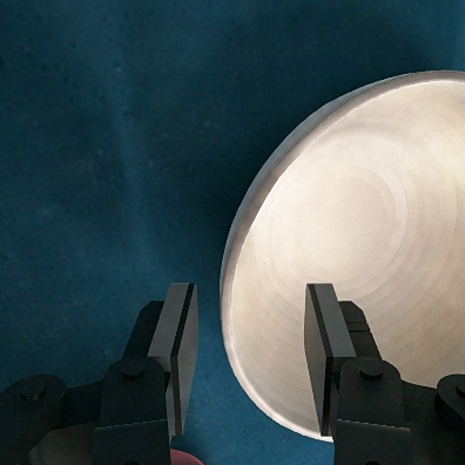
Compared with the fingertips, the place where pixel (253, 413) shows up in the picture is lower.
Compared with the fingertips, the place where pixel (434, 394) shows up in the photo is lower.
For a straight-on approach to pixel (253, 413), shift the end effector 1 millimetre right and 80 millimetres down.
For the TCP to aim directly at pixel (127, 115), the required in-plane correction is 39 millimetres left and 48 millimetres up.
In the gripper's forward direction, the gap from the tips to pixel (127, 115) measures 45 millimetres.
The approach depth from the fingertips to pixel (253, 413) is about 57 millimetres.
